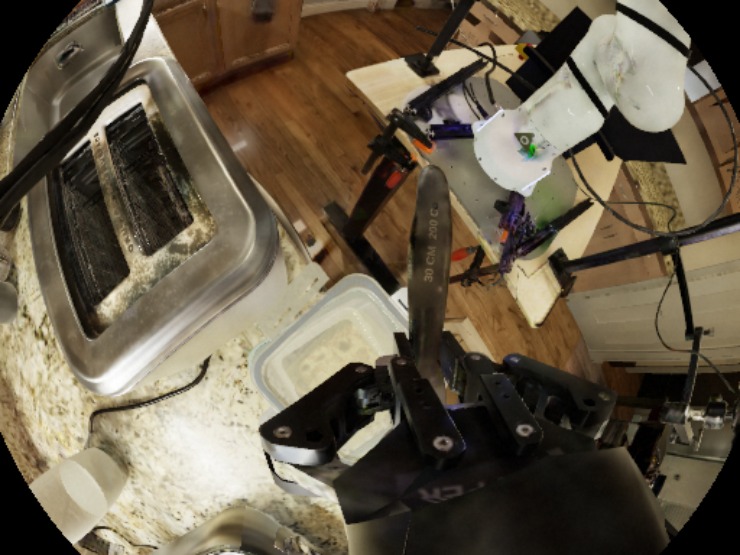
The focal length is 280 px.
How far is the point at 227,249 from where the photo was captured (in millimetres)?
137

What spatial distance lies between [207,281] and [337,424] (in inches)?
3.88

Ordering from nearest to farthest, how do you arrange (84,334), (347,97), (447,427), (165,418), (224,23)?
1. (447,427)
2. (84,334)
3. (165,418)
4. (224,23)
5. (347,97)

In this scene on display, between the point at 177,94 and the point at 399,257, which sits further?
the point at 399,257

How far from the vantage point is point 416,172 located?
1.512m

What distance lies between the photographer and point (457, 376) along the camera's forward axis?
12.6 centimetres

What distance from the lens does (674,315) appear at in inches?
36.51

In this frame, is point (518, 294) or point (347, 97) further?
point (347, 97)

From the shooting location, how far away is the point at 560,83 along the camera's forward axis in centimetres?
26.2

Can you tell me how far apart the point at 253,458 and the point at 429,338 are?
303 millimetres

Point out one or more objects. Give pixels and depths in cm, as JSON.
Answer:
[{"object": "wooden cabinet", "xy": [279, 36], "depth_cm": 114.2}, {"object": "silver toaster", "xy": [145, 265], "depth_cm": 13.1}]

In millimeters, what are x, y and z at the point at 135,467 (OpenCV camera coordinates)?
(-335, 271, 223)

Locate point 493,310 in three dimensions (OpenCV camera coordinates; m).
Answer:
(0.729, 0.192, 1.511)

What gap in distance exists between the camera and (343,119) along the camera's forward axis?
4.721 ft

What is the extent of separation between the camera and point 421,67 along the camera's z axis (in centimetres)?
52.4

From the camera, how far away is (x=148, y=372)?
12.2cm

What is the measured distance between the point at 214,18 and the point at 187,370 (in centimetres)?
156.1

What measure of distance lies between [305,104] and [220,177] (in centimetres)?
160.5
